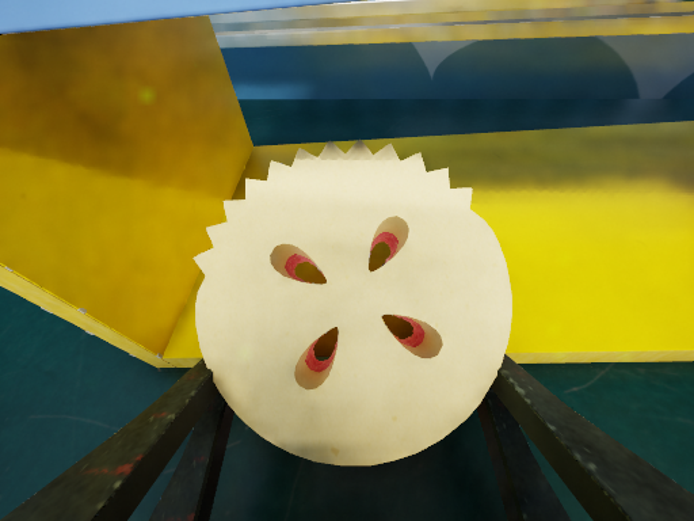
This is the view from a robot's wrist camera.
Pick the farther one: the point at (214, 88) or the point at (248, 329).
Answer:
The point at (214, 88)
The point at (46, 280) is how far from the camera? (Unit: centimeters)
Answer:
Around 8.3 cm
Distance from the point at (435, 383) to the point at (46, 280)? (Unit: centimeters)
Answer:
Around 12.2 cm
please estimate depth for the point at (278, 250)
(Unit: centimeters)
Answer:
Around 9.0 cm
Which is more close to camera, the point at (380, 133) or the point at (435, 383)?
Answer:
The point at (435, 383)
